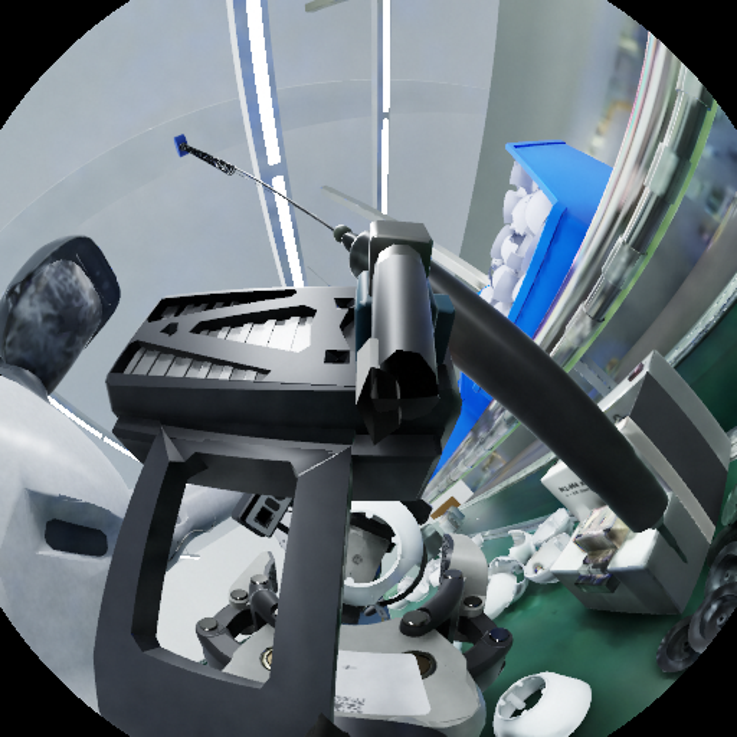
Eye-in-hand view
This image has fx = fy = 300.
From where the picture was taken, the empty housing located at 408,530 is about 14.8 cm away.
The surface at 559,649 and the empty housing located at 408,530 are 22.0 cm apart.
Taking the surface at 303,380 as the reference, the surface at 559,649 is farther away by 10.2 cm.
